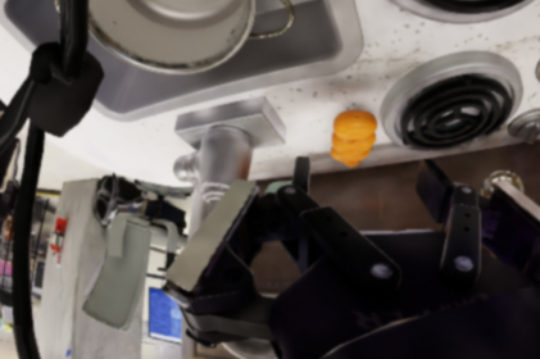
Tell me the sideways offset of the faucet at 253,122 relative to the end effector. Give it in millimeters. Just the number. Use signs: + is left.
78
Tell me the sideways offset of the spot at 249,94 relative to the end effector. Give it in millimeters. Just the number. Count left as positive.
81
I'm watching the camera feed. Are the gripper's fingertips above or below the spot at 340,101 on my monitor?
below
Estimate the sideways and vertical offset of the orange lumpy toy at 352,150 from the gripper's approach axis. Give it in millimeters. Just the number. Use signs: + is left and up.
(-4, -23)
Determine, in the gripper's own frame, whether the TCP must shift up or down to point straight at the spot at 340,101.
up
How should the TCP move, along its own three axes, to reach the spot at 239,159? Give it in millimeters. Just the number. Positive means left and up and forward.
(89, -18, 50)
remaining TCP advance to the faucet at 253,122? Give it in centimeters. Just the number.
6.4
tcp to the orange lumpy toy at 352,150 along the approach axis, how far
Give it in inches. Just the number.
3.3
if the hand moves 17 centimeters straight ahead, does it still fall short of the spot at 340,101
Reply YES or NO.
NO
